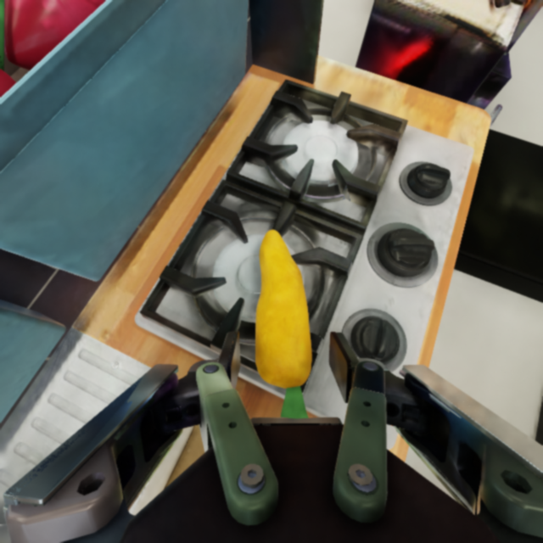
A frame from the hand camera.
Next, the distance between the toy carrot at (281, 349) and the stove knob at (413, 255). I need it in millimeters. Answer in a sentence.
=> The toy carrot at (281, 349) and the stove knob at (413, 255) sit about 136 mm from each other.
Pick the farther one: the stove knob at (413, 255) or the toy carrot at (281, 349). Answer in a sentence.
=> In terms of distance to the camera, between the stove knob at (413, 255) and the toy carrot at (281, 349) the larger belongs to the stove knob.
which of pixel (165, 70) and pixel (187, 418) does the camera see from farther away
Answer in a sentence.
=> Of the pair pixel (165, 70) and pixel (187, 418), the one farther out is pixel (165, 70).
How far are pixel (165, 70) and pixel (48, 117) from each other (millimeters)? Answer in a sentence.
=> A straight line from pixel (165, 70) to pixel (48, 117) would be 80 mm long.
